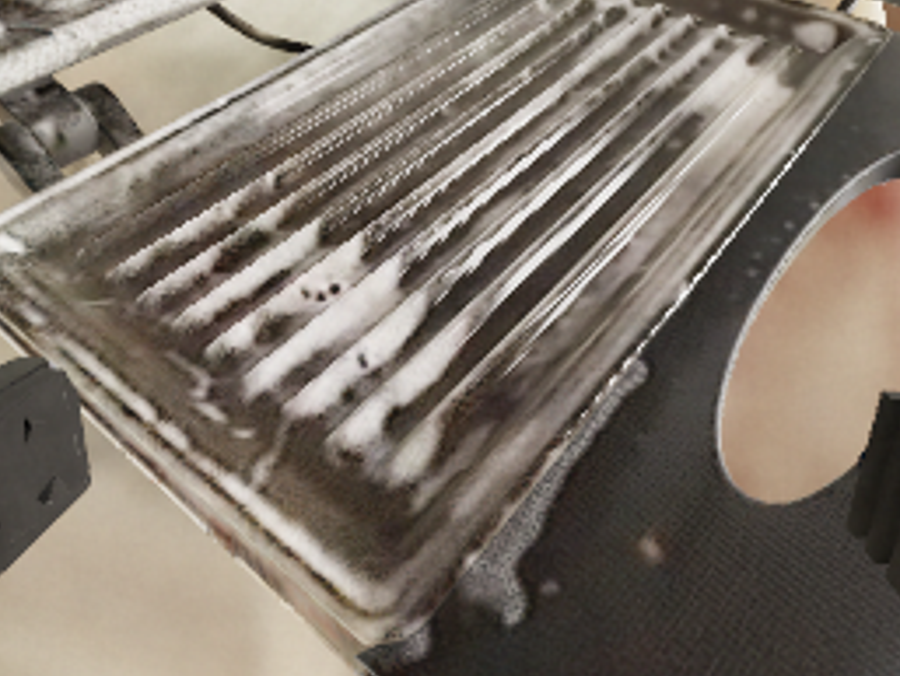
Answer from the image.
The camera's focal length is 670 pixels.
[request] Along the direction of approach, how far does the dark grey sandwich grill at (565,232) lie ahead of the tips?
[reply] Around 8.6cm
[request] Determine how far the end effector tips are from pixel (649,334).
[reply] Around 6.4cm
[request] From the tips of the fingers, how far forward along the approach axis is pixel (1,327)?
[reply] Around 5.6cm
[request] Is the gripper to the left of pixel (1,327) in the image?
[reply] No
